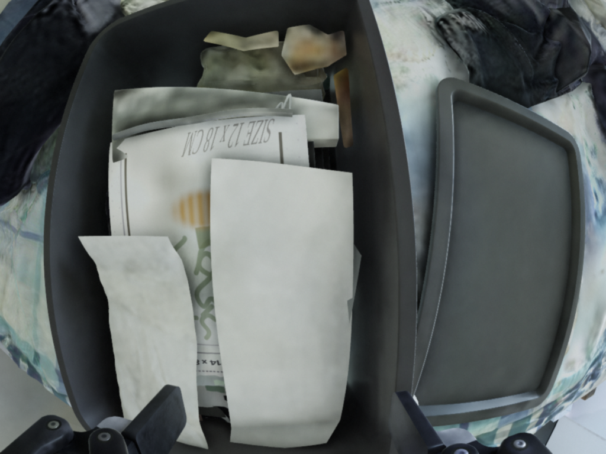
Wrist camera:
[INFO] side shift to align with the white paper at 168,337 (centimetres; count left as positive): +8.0
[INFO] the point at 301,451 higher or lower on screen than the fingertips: lower
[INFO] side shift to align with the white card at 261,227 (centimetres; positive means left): +1.6
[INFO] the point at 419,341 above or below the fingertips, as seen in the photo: above
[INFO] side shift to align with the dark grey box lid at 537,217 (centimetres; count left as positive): -27.7
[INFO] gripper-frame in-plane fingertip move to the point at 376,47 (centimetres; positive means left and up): [-5.4, +19.1]
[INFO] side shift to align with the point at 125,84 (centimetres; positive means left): +17.2
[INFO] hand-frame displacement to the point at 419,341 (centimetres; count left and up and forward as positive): [-11.1, -2.2, +10.5]
